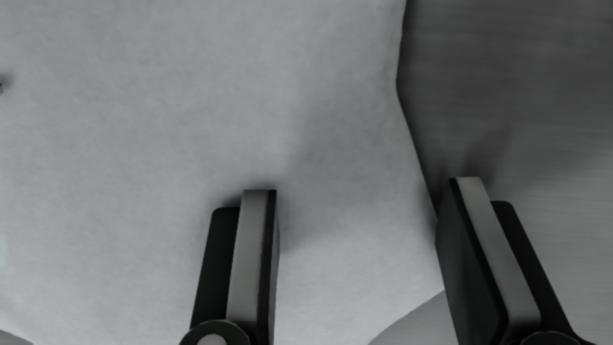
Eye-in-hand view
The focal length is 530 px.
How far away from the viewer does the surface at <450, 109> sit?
Roughly 113 millimeters.
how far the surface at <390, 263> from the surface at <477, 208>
Roughly 30 millimeters.
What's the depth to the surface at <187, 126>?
Roughly 103 millimeters.
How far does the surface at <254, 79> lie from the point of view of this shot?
Roughly 97 millimeters.
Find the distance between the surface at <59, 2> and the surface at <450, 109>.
Roughly 78 millimeters.
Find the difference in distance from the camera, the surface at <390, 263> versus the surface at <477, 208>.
Roughly 22 millimeters.
